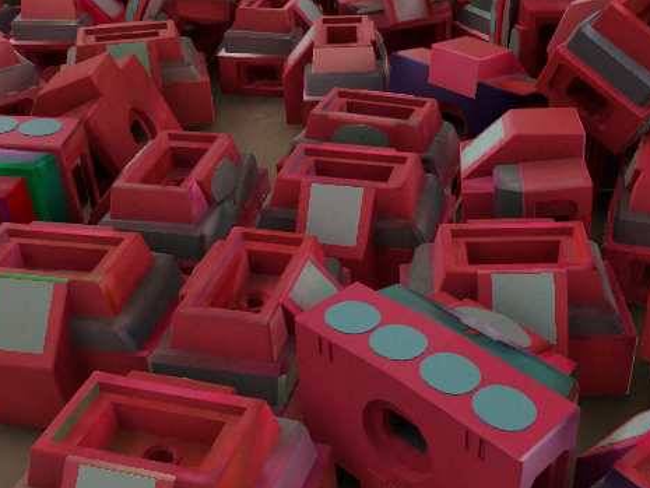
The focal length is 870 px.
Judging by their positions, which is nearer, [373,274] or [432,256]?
[432,256]

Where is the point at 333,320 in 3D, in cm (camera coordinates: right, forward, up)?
(0.2, 14.6, -1.3)

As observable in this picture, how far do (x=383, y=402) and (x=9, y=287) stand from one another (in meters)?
0.080

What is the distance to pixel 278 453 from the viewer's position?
0.141m

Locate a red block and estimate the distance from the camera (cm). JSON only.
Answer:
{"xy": [632, 73], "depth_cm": 20.5}

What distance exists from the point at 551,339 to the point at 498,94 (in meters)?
0.096

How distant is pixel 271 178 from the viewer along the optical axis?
0.268m

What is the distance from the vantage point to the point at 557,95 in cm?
22.1

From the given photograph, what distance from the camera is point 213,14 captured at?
0.315 metres

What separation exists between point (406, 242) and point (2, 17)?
214 millimetres

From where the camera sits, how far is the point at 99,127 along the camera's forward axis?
0.233 m

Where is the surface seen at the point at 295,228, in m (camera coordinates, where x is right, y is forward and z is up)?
(-0.007, 0.207, 0.004)

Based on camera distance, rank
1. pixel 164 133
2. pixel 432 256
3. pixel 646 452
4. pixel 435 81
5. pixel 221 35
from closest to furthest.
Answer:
pixel 646 452
pixel 432 256
pixel 164 133
pixel 435 81
pixel 221 35

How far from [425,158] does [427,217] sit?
26 mm

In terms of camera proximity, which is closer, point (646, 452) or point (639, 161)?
point (646, 452)

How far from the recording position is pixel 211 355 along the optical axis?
0.537 feet

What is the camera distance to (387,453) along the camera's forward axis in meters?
0.147

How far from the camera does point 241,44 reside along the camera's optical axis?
0.313m
